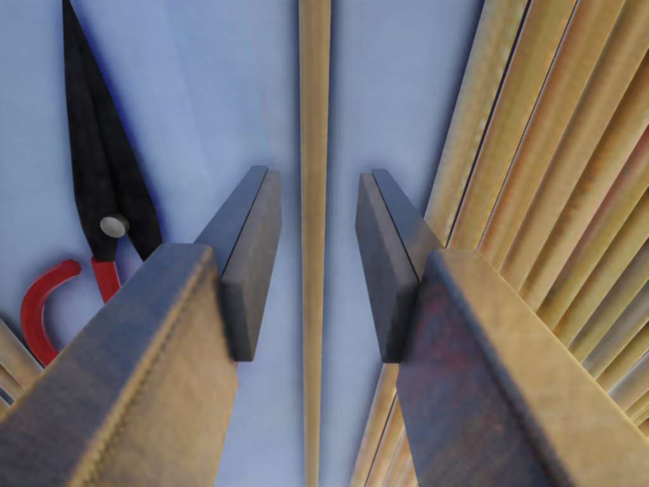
The remaining forward travel before the fingers are even with the red handled scissors at <92, 108> is 15 millimeters.
Projected onto the approach axis, the distance from the fingertips to the tan stick at <474, 117> comes to 10 millimeters.
Along where the gripper points, the separation between its tips and the point at <618, 200> is 11 millimeters.
Only counting the approach direction, the point at <642, 34> is forward of the fingertip plane by 10 millimeters.
The arm's lateral step to align the jaws with the tan stick at <474, 117> is 44 millimeters to the right.
I need to move sideways to line up with the red handled scissors at <92, 108>, and the move is 64 millimeters to the left.
